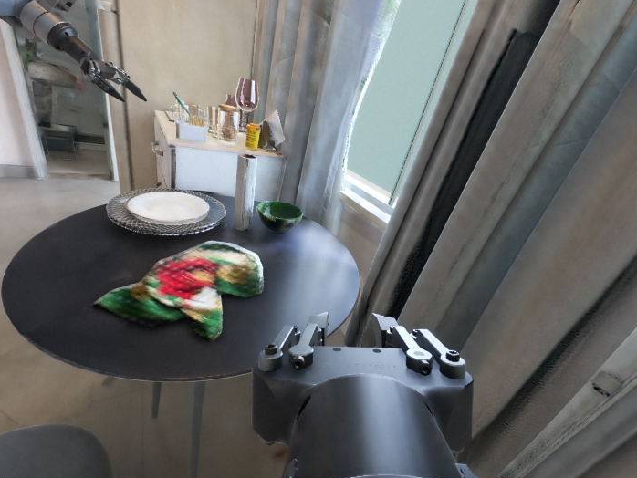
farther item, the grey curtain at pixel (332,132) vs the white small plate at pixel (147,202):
The grey curtain
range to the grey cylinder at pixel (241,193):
716 mm
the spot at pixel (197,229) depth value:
685 mm
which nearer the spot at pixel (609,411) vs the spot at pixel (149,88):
The spot at pixel (609,411)
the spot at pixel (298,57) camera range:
885 mm
